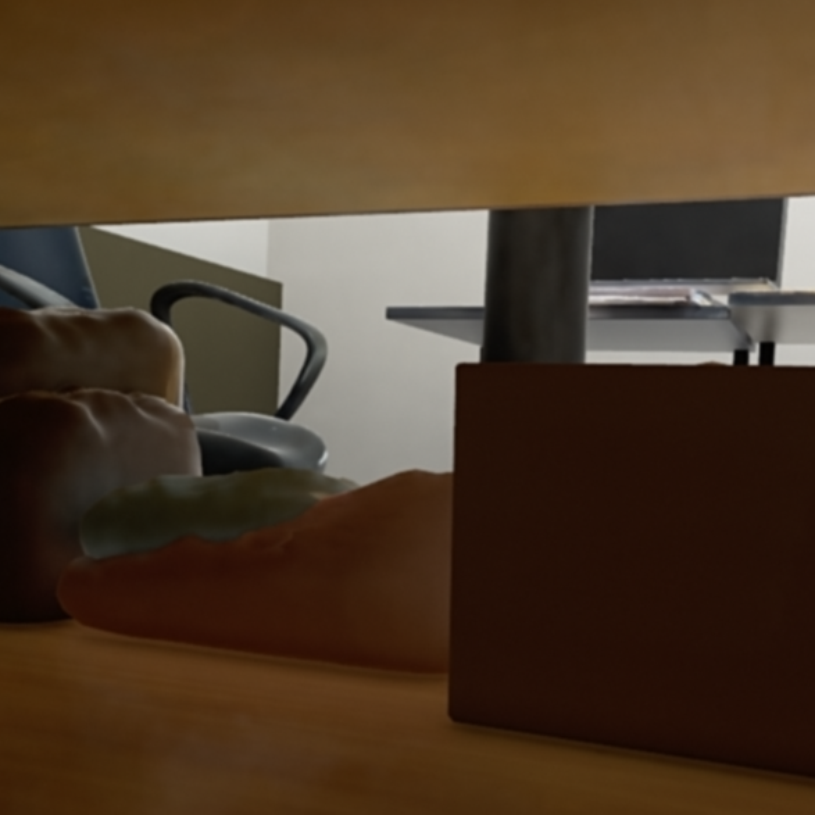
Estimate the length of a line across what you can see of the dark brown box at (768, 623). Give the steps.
True size: about 21.6 cm
Edges: (766, 770), (774, 365)
Size in the image = sqrt((774 - 766)^2 + (770 - 365)^2) = 405 px
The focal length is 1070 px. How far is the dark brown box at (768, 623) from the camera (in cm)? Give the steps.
Distance from the camera = focal length * true size / size in the image = 1070 * 21.6 / 405 = 57.1 cm
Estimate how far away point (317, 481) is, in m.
0.87
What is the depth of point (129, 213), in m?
1.12
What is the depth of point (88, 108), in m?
0.74
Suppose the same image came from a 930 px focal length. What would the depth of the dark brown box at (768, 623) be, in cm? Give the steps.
Distance from the camera = focal length * true size / size in the image = 930 * 21.6 / 405 = 49.6 cm
